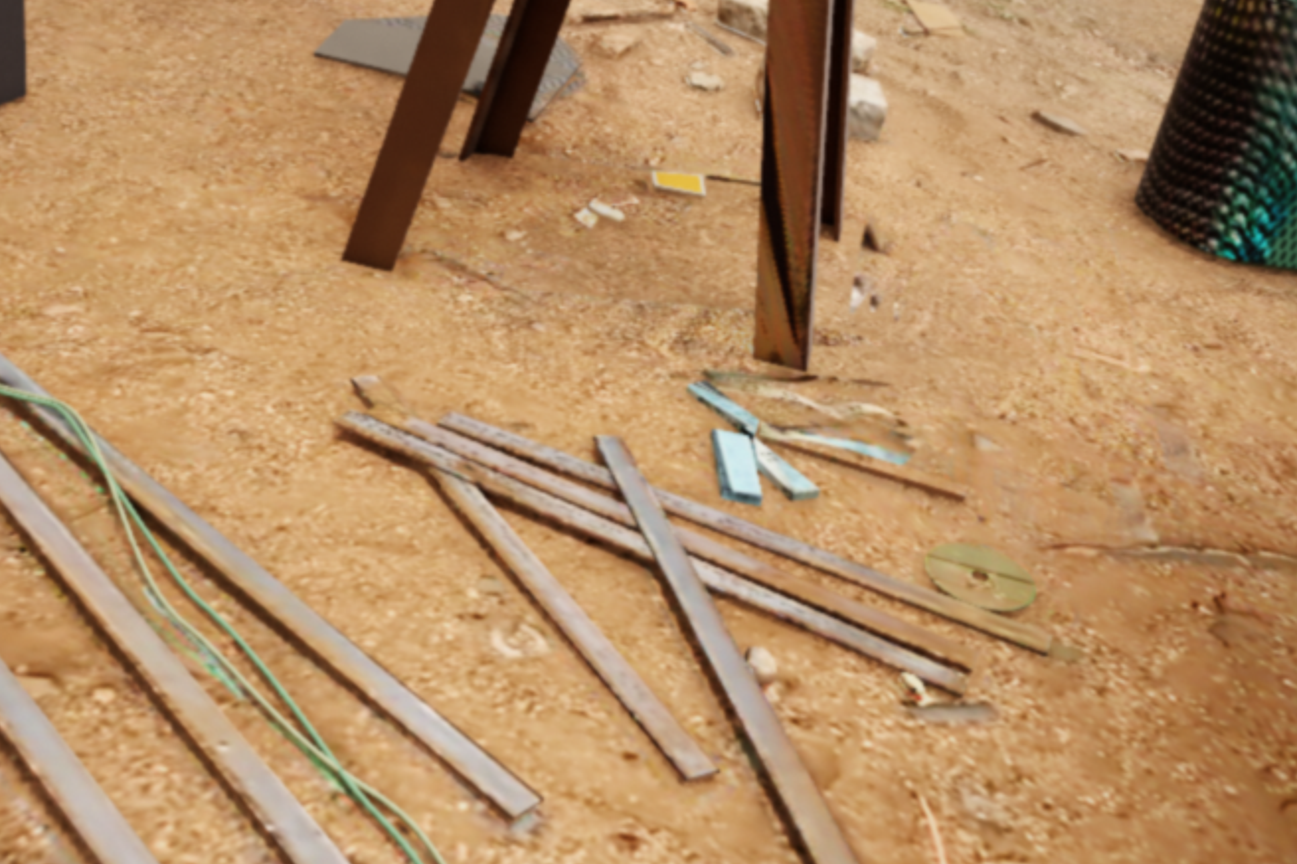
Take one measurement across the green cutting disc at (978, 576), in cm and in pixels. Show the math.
Real size ~ 6.3 cm
Edge pixels: (925, 556), (1034, 597)
Size in pixels = sqrt((1034 - 925)**2 + (597 - 556)**2) = 116 px
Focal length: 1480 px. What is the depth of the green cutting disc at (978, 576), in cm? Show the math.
Distance = focal length * real size / size in pixels = 1480 * 6.3 / 116 = 80.4 cm
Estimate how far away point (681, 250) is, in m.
1.172
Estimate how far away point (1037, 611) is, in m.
0.826
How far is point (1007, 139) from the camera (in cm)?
151.7
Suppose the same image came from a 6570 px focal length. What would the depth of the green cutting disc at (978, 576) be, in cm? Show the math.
Distance = focal length * real size / size in pixels = 6570 * 6.3 / 116 = 356.8 cm
